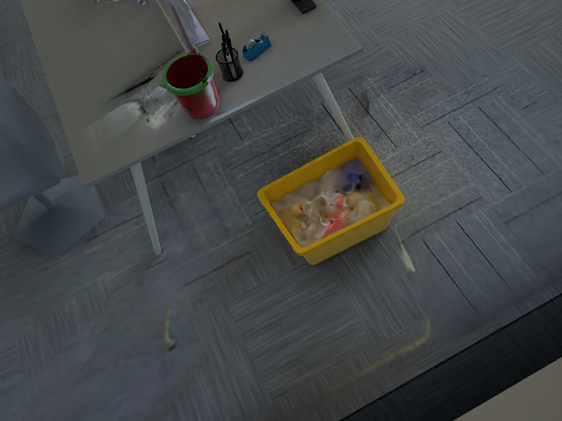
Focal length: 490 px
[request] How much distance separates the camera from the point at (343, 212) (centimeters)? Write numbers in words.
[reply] two hundred twenty-seven centimetres
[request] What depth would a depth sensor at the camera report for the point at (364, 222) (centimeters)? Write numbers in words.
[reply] two hundred nine centimetres
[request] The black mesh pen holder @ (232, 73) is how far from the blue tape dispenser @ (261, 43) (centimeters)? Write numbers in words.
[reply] nineteen centimetres
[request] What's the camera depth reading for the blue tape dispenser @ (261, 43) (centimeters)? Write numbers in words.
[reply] one hundred ninety-six centimetres
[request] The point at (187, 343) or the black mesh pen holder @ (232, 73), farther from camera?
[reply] the point at (187, 343)
